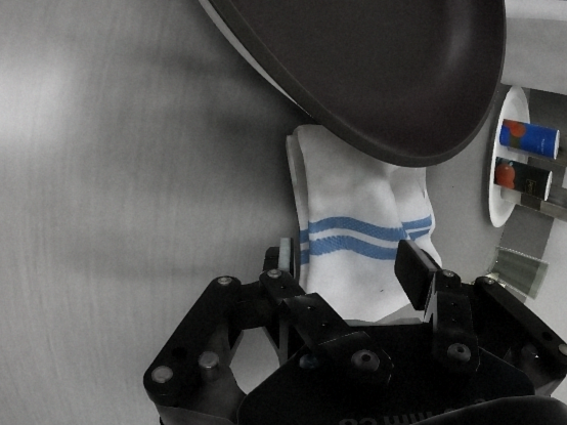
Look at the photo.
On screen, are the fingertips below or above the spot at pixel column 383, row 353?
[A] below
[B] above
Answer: [B]
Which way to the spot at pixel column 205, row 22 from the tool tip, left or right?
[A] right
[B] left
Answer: [B]
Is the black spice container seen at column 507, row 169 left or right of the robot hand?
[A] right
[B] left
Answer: [A]
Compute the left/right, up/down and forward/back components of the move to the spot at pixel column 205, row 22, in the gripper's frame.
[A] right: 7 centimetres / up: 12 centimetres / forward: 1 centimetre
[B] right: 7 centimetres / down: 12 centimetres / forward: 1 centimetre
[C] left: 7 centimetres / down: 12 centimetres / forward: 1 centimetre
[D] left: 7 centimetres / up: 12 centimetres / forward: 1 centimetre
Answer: [D]
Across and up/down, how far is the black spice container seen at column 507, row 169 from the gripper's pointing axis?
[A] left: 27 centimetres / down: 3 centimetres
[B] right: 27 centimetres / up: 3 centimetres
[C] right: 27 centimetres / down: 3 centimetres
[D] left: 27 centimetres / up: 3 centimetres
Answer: [B]
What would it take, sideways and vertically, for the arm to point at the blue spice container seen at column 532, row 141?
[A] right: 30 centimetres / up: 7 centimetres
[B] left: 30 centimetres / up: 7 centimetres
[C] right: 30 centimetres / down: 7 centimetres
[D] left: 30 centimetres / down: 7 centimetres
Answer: [A]
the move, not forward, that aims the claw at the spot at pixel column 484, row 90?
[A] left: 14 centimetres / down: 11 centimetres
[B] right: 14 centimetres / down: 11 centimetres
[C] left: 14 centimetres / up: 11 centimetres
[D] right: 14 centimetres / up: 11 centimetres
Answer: [D]
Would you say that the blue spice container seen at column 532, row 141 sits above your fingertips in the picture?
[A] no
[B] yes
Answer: [B]
